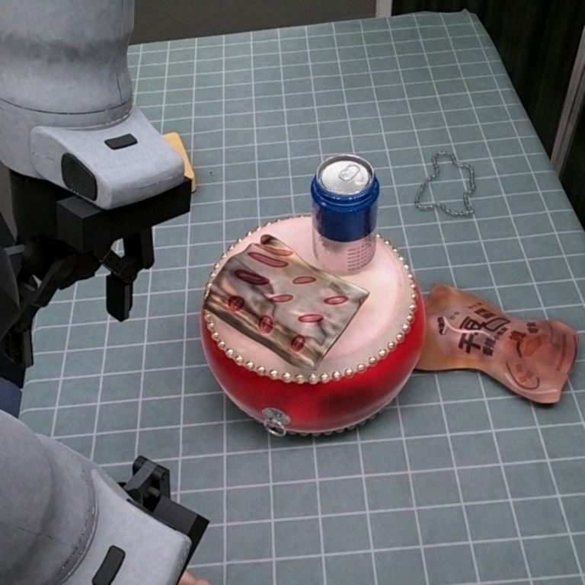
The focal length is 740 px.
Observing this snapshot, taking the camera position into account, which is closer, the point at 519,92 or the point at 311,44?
the point at 311,44

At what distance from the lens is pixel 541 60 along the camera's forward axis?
1.520m

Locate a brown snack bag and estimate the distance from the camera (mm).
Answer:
(477, 327), 840 mm

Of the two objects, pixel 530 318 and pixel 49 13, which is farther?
pixel 530 318

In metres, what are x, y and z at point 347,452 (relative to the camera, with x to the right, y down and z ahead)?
(0.058, 0.170, 0.787)

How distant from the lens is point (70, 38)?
16.73 inches

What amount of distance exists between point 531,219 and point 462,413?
314 millimetres

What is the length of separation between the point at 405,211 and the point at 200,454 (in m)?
0.433

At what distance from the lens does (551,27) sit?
1454mm

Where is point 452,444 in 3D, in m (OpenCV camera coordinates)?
(0.169, 0.161, 0.786)

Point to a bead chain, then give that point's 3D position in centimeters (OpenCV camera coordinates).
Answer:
[440,152], at (21.2, -20.0, 106.6)

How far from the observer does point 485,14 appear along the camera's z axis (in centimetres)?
151.1

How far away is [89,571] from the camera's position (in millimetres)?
391

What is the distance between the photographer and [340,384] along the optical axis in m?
0.714

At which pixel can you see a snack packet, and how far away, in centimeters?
(319,303), 70.3 centimeters

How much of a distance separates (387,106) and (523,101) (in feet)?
1.952

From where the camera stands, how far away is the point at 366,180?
69.7 cm

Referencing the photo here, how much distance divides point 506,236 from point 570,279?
10.0 cm

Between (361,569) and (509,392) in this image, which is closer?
(361,569)

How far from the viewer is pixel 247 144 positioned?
111.7 cm
